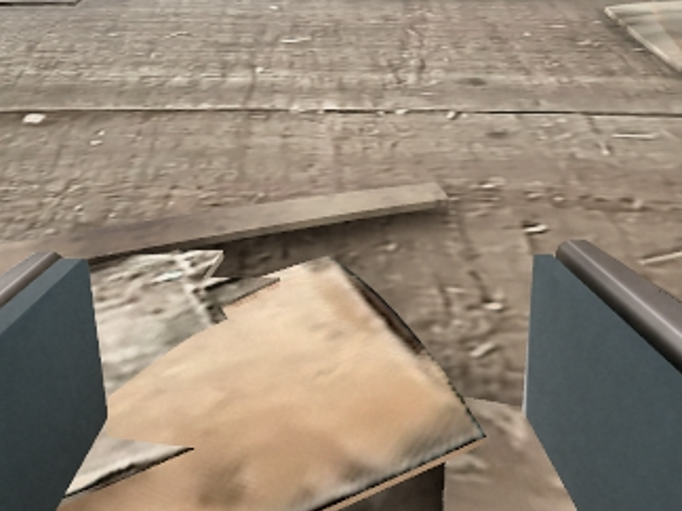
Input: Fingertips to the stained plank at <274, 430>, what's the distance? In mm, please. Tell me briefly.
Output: That's about 72 mm.
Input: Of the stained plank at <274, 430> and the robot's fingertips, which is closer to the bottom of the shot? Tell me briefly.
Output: The stained plank at <274, 430> is closer to the bottom edge than the robot's fingertips.
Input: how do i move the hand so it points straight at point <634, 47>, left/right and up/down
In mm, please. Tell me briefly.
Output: 166 mm right and 31 mm up in the gripper frame.
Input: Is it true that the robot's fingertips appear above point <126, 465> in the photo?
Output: Yes.
